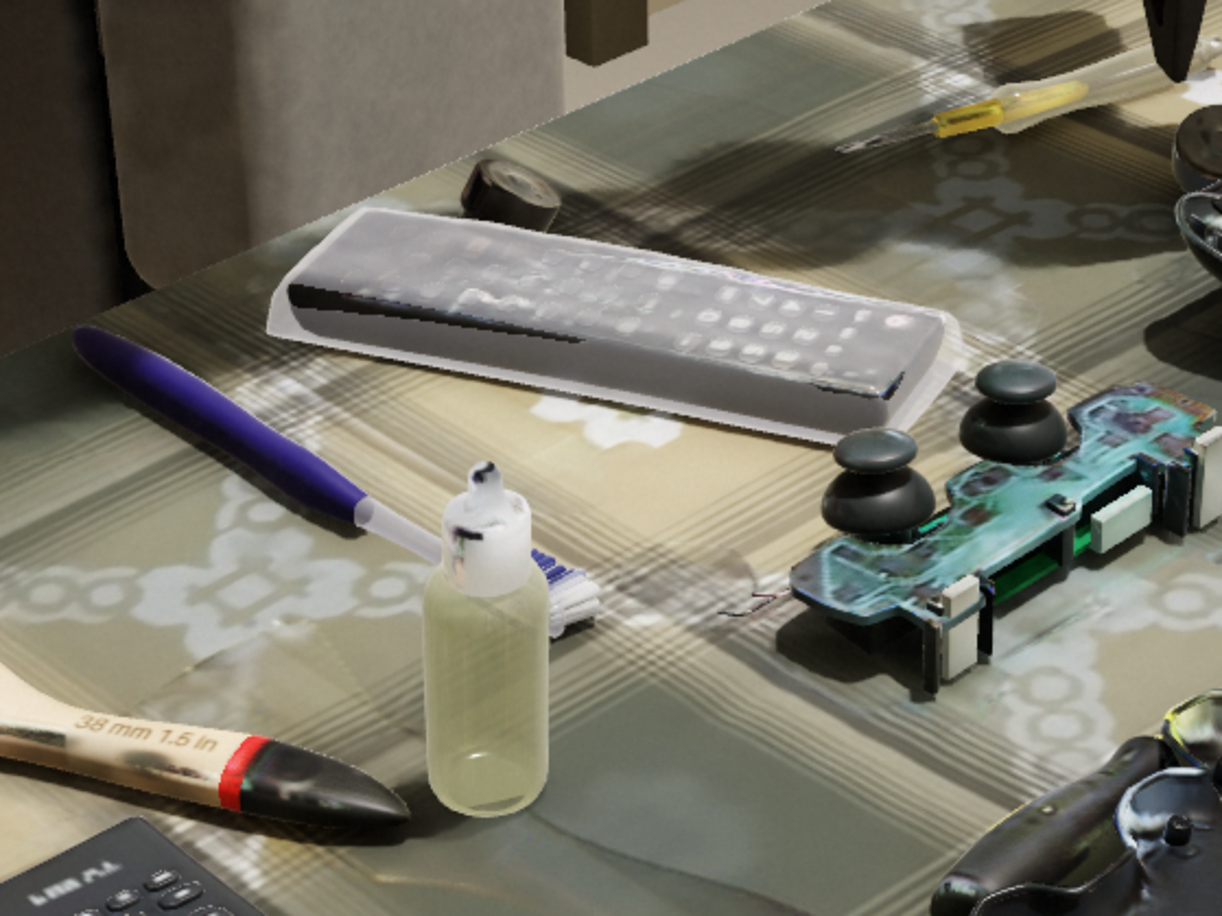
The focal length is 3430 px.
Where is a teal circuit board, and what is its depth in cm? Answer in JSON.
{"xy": [866, 580], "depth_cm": 78.0}
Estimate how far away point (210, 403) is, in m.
0.866
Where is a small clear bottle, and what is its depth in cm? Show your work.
Location: (508, 720)
Opposite edges: (424, 687), (548, 687)
Size in the image = 548 - 424 = 124 px
Real size: about 2.6 cm
Depth = focal length * real size / size in the image = 3430 * 2.6 / 124 = 71.9 cm
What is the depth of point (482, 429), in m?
0.875
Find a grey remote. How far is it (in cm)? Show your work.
Location: (851, 374)
Opposite edges: (299, 262), (944, 386)
Size in the image = sqrt((944 - 299)^2 + (386 - 262)^2) = 657 px
Real size: about 17.4 cm
Depth = focal length * real size / size in the image = 3430 * 17.4 / 657 = 90.8 cm
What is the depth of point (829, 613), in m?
0.773
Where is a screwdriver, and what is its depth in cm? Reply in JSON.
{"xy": [1008, 101], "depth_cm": 99.2}
